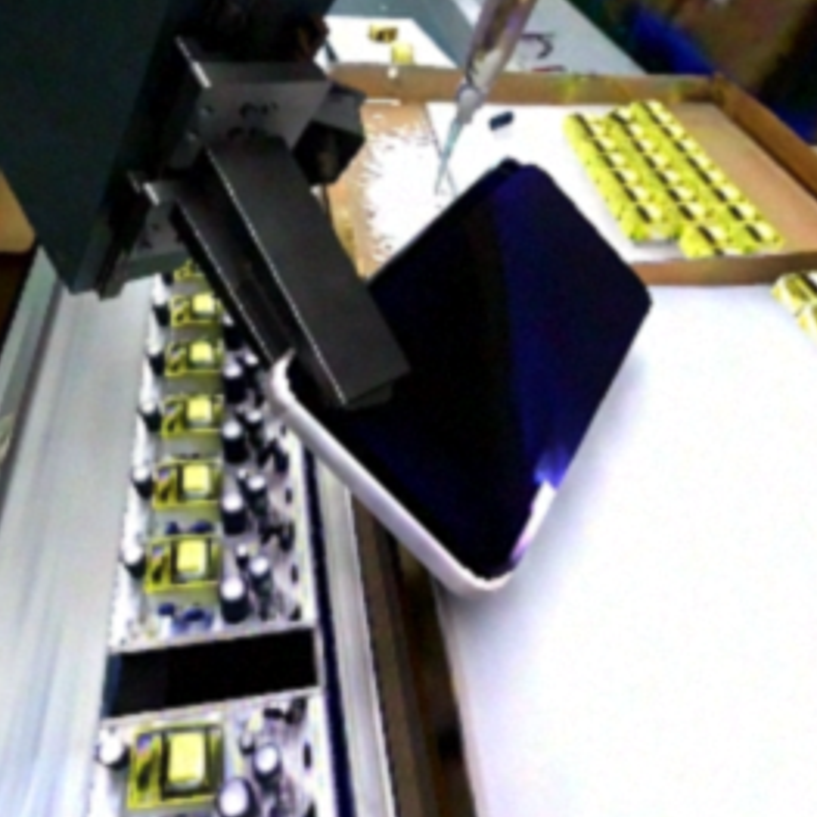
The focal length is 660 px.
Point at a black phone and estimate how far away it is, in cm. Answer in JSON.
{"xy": [523, 278], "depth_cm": 22.0}
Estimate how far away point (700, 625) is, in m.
0.193
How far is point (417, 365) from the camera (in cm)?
17.6
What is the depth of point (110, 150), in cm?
16.8
